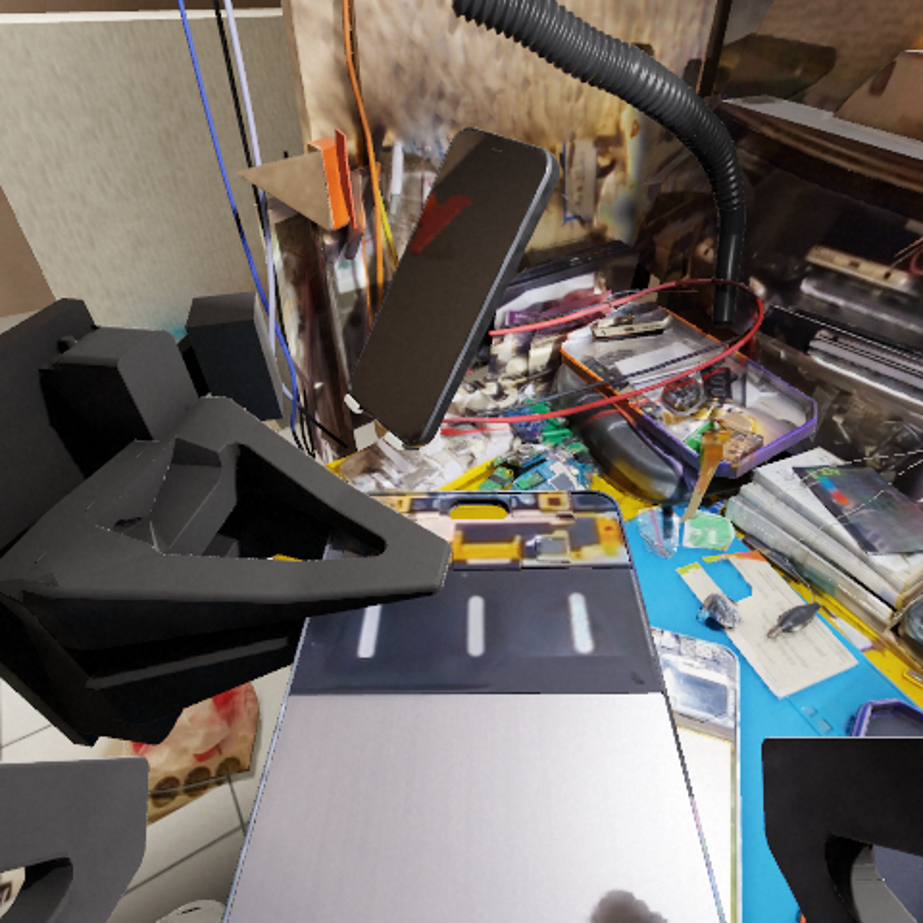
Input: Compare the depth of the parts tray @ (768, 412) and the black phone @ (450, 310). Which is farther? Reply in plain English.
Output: Of the parts tray @ (768, 412) and the black phone @ (450, 310), the more distant from the viewpoint is the parts tray.
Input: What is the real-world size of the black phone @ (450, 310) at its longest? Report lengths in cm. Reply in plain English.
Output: In real life, the black phone @ (450, 310) is about 17.3 centimeters long.
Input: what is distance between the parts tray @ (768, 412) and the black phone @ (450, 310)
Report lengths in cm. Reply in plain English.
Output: The distance separating the parts tray @ (768, 412) and the black phone @ (450, 310) is roughly 21.7 centimeters.
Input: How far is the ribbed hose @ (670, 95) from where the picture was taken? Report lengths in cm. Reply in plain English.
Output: The distance from the camera to the ribbed hose @ (670, 95) comes out to 28.2 centimeters.
